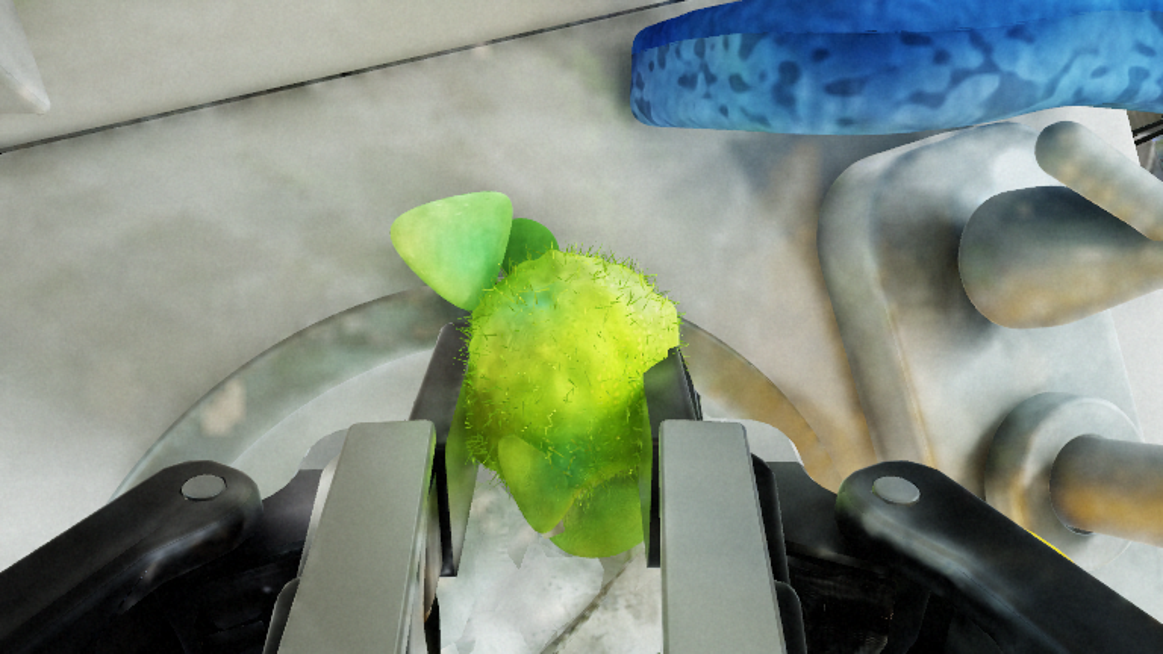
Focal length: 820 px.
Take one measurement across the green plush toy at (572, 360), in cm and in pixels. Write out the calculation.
True size ~ 3.5 cm
Opposite edges: (466, 398), (681, 322)
Apparent size = sqrt((681 - 466)**2 + (398 - 322)**2) = 228 px
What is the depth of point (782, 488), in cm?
9.9
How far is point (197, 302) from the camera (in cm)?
14.1
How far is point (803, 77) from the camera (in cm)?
11.4
